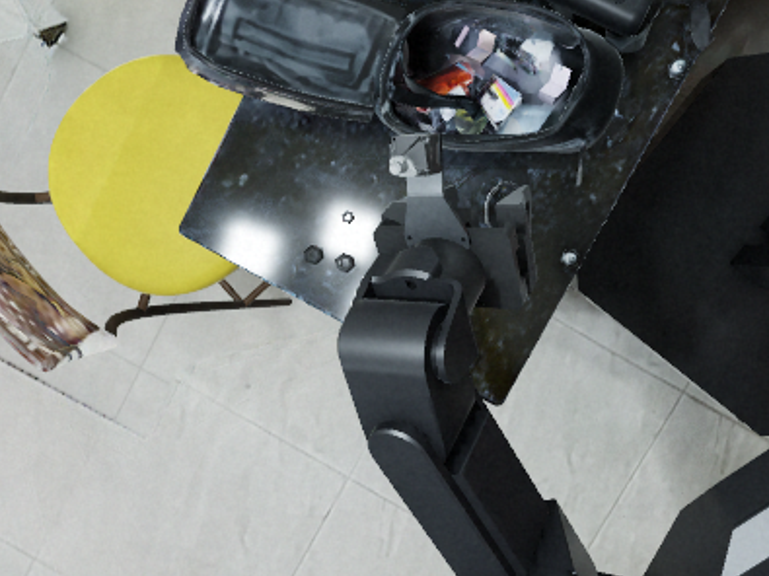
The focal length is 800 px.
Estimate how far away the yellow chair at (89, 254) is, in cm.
118.9
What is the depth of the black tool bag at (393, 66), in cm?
72.5
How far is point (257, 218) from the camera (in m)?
0.863
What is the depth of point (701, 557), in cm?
58.6
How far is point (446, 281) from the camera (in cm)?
49.7
